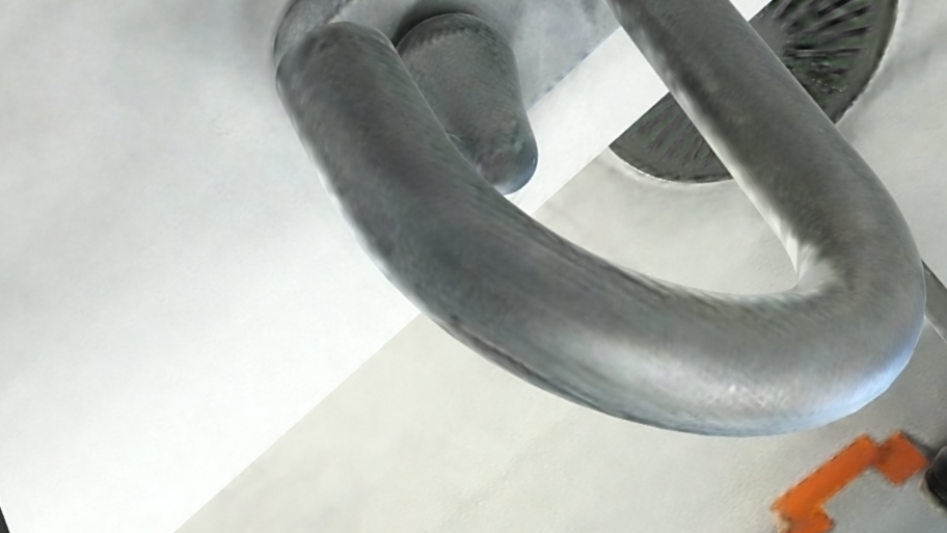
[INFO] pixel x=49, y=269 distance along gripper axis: 17.7 cm
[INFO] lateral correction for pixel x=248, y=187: left
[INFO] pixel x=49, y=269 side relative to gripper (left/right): left
